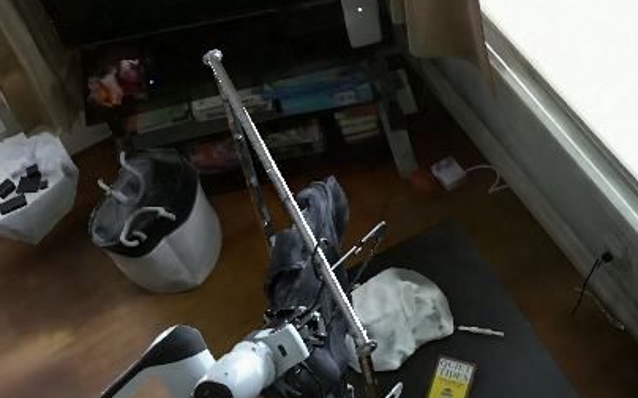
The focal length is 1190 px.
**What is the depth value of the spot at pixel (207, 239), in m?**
4.05

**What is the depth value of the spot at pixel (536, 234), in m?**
4.02

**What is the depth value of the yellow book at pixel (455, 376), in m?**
3.26

